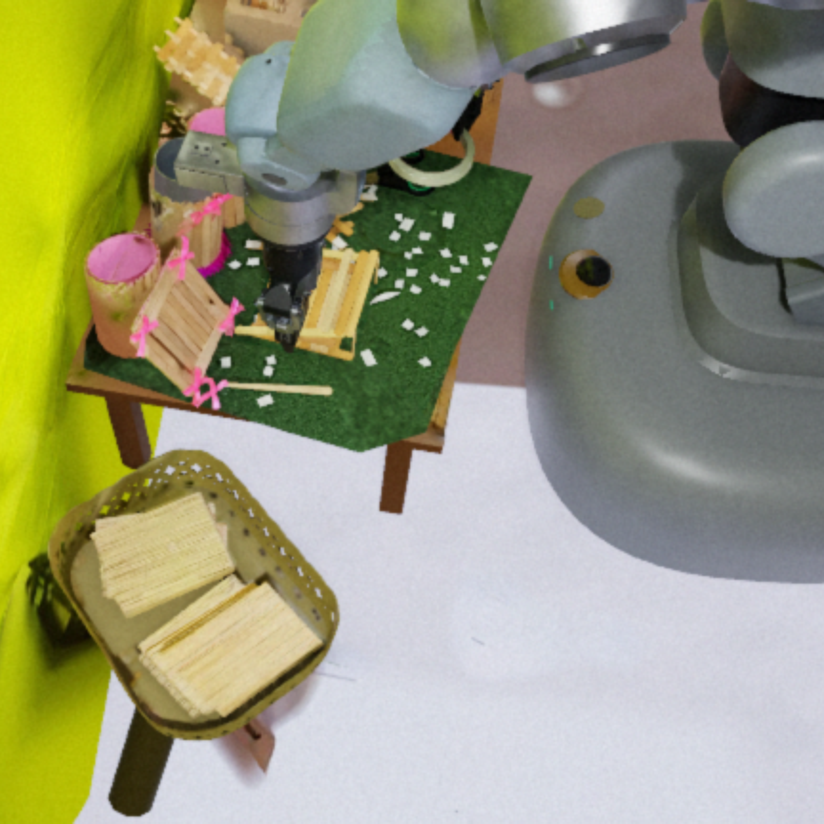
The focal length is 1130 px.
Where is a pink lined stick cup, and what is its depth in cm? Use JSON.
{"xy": [124, 287], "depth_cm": 102.8}
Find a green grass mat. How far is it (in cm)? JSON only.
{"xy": [370, 403], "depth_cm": 112.4}
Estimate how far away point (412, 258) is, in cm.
122.5
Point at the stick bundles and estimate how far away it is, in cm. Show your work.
Location: (237, 662)
Endpoints: (180, 692), (293, 611)
Size in pixels = √((293 − 180)² + (692 − 611)²) = 139 px
Actual size ≈ 12.5 cm
Depth = focal length × actual size ÷ size in pixels = 1130 × 12.5 ÷ 139 = 101.6 cm
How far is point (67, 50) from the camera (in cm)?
85.4
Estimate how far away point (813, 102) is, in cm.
99.4
